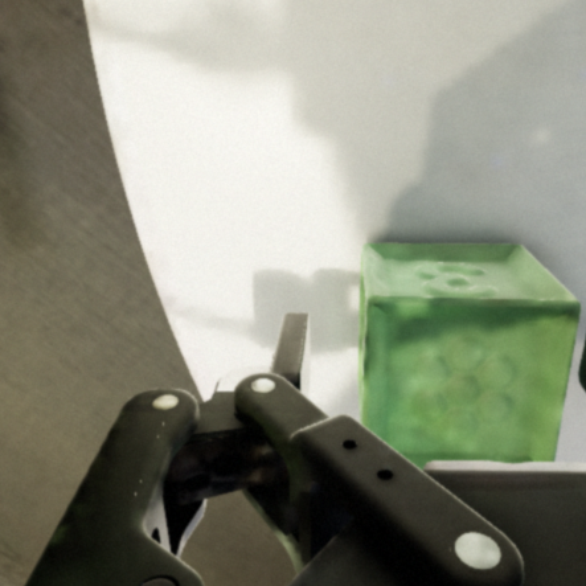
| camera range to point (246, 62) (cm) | 17.4 |
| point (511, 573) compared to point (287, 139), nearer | point (511, 573) |
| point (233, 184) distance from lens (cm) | 18.7 |
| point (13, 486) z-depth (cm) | 160.7 |
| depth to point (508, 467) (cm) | 9.6 |
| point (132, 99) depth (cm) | 18.1 |
